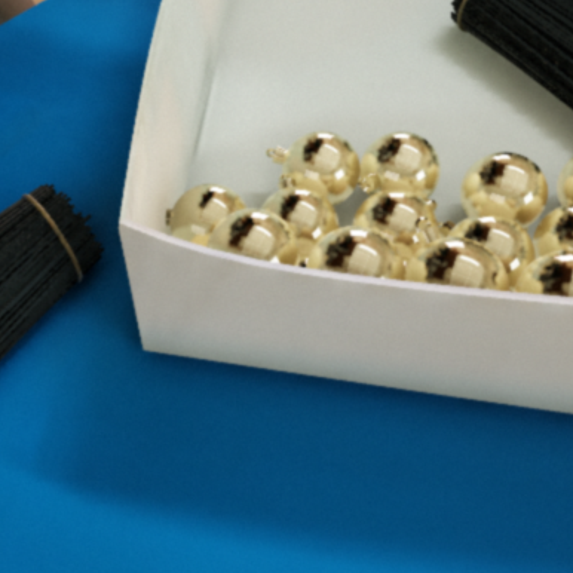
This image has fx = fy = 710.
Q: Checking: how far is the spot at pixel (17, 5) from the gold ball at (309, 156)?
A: approximately 18.5 in
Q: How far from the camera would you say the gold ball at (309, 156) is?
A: approximately 10.9 in
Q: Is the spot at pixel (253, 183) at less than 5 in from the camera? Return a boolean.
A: false
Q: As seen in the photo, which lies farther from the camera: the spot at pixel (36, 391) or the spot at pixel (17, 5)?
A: the spot at pixel (17, 5)
